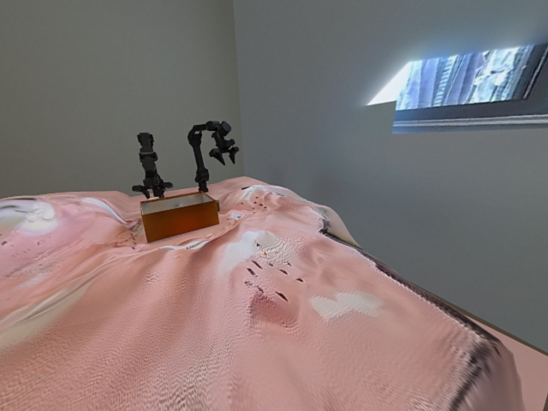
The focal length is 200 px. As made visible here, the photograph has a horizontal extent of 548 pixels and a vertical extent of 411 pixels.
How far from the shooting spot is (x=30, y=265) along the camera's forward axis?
20.31 inches

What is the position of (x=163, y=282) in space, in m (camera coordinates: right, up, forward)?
(-0.284, -0.197, 0.477)

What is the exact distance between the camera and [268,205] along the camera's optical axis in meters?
0.95

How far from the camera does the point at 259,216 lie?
2.907 feet

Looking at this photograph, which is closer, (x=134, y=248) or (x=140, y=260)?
(x=140, y=260)

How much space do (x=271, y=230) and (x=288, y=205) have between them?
24.4 cm

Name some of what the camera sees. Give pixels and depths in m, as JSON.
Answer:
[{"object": "pink duvet", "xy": [300, 223], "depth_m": 0.814}, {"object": "orange open box", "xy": [199, 216], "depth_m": 0.816}]

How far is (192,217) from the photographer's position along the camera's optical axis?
80.0 cm

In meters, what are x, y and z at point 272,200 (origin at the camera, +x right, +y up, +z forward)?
(-0.014, 0.022, 0.963)

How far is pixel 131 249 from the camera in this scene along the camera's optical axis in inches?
26.36

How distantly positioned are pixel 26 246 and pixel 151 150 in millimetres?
620

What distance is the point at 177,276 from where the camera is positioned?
1.619 feet

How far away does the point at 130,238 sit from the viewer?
28.77 inches

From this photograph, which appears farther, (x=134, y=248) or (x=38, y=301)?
(x=134, y=248)

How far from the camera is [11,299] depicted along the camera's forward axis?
438 millimetres

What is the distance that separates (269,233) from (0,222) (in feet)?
2.66

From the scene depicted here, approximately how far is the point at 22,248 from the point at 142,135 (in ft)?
2.44
